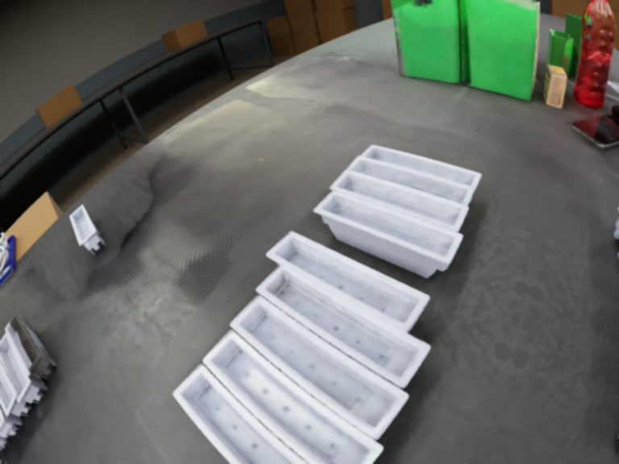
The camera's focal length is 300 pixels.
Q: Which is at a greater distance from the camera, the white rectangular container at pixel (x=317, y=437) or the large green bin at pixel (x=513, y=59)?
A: The large green bin.
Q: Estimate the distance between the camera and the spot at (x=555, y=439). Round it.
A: Around 13cm.
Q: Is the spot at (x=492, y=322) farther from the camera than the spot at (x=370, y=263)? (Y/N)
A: N.
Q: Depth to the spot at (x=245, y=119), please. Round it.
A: Around 60cm.
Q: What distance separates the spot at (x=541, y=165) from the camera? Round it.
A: Around 32cm.
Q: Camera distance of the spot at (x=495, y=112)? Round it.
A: Around 44cm.
